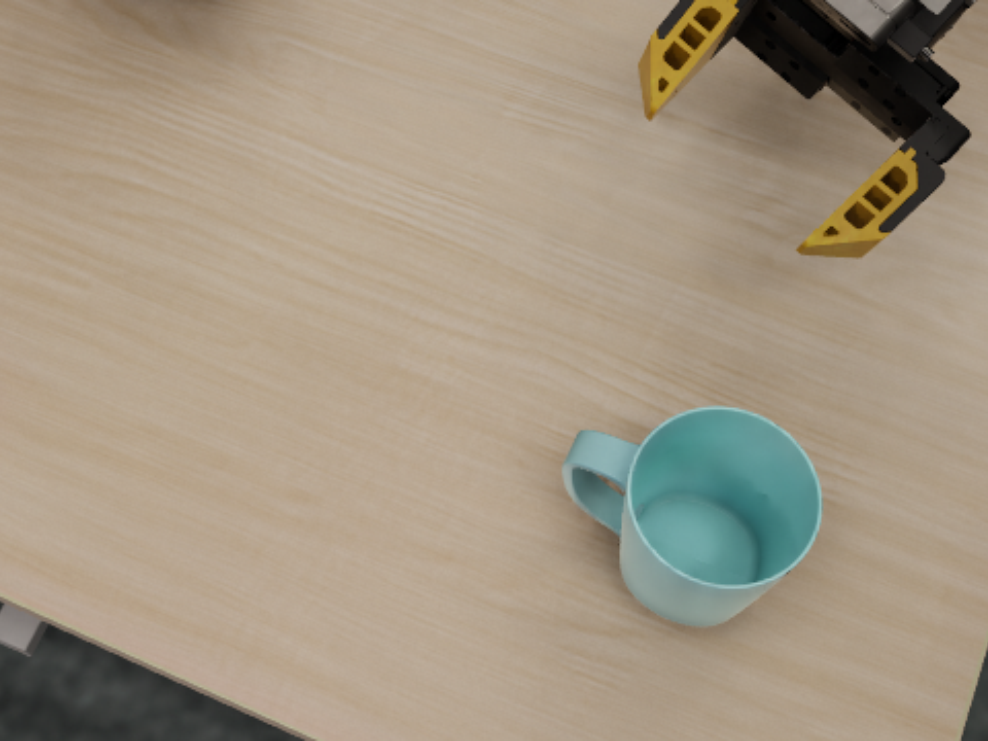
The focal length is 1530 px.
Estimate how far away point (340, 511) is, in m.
0.814
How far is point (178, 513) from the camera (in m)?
0.818
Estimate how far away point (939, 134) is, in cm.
71.3
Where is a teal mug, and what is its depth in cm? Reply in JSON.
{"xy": [696, 517], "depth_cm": 80.0}
